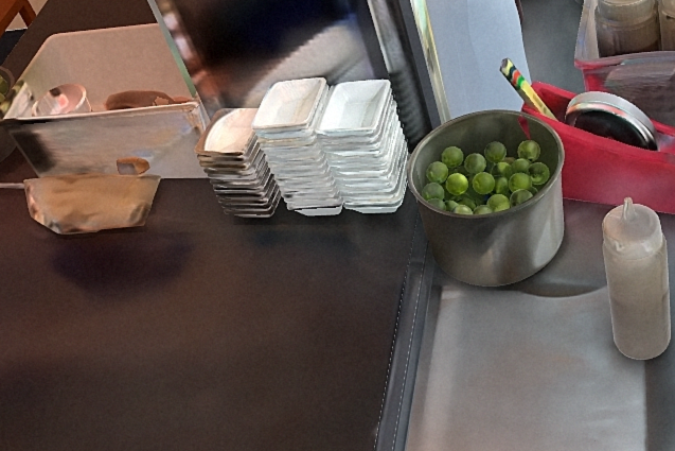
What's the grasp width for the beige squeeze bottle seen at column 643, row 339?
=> 5.0cm.
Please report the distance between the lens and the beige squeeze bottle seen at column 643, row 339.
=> 84.9cm.
